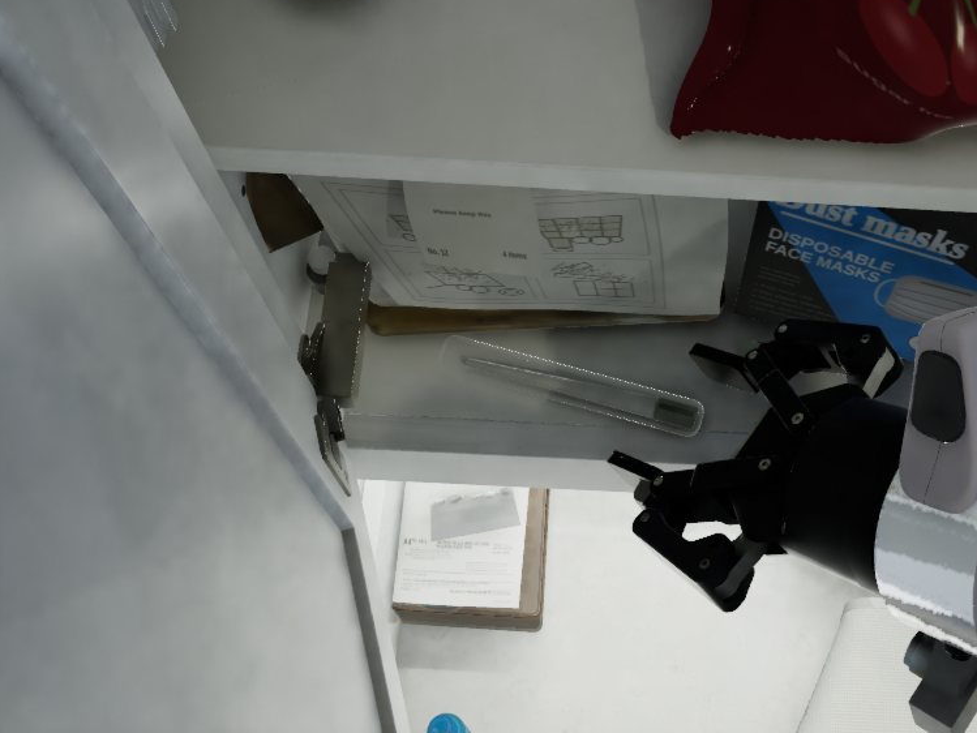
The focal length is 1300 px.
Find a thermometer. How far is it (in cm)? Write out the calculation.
Pixel: (604, 402)
Endpoints: (440, 350), (701, 421)
Size in the image = √((701 - 440)² + (421 - 350)²) = 270 px
Physical size ≈ 14.0 cm
Distance from the camera = focal length × physical size / size in the image = 1300 × 14.0 / 270 = 67.4 cm
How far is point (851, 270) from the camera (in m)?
0.62
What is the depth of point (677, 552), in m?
0.55
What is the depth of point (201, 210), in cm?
41.1
